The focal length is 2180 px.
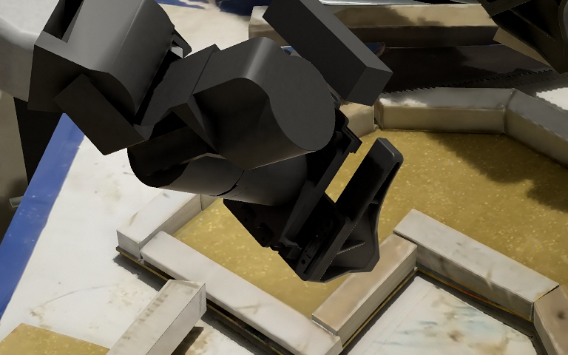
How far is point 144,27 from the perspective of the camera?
1.255 metres

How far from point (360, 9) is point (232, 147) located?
23.25 inches

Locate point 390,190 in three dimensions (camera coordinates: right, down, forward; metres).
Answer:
(0.083, 0.010, 1.705)

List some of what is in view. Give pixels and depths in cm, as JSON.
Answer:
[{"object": "long whitish-grey bar", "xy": [177, 313], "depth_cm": 156.8}]

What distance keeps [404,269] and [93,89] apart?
0.455 m

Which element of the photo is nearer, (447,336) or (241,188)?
(241,188)

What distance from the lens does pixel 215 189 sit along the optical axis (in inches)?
51.21

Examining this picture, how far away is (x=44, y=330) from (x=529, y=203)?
15.30 inches

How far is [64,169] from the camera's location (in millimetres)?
1736

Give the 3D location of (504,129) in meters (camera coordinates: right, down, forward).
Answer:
(0.176, -0.039, 1.745)

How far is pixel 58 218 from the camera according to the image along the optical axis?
170.0cm

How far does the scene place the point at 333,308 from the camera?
5.207 feet

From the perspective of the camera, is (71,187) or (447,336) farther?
(71,187)

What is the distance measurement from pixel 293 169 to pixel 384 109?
0.417 m

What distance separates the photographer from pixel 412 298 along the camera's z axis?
163.6 cm

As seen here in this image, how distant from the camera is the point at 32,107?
1.269 metres

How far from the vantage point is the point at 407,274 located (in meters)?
1.639

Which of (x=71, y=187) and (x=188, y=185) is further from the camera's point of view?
(x=71, y=187)
